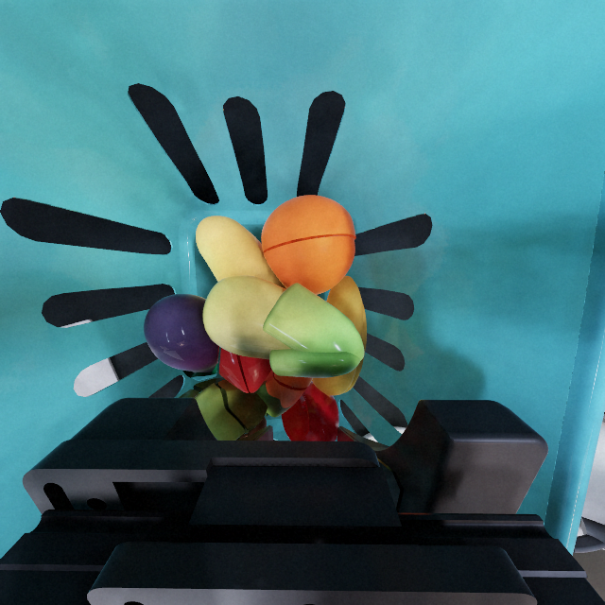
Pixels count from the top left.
### What's the straight-line gap from fingertip to pixel 169,146? Round it. Tell me briefly.
Around 22 centimeters to pixel 169,146.

### Please give the three-axis offset from the jaws to pixel 33,225. Round it. Tell me briefly.
Should be 18 centimeters to the left, 14 centimeters up and 4 centimeters forward.

### What lateral and vertical jog brings the TCP onto the line toward pixel 219,192? Round it. Tell me briefly.
Shift it 5 centimeters to the left and 15 centimeters up.

### How far is pixel 219,192 beyond where the jaws currently end, along the gripper axis? Round it. Tell me briefly.
Around 3 centimeters forward.

